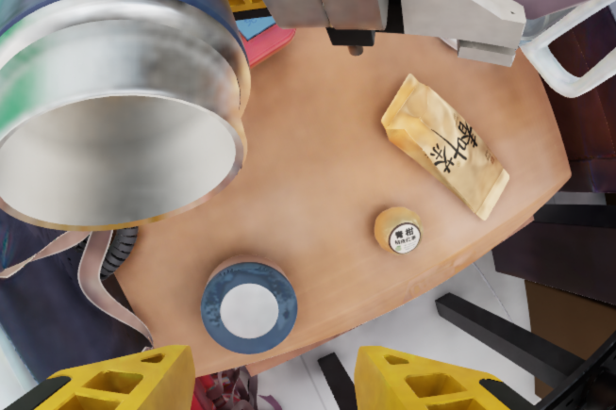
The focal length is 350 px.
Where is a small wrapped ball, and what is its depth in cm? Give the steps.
Position in the image: (404, 224)
Edge pixels: (399, 206), (399, 255)
Apparent span = 255 - 206 = 49 px
Actual span: about 3.5 cm
Distance from the camera = focal length * actual span / apparent span = 350 * 3.5 / 49 = 25.0 cm
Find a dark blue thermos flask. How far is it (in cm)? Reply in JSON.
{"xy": [133, 144], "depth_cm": 10.1}
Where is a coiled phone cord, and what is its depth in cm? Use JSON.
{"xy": [113, 254], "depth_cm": 23.8}
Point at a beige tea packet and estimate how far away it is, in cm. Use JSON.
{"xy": [441, 151], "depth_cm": 23.5}
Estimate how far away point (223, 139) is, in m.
0.08
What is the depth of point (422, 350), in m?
0.75
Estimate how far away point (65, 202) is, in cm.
8.3
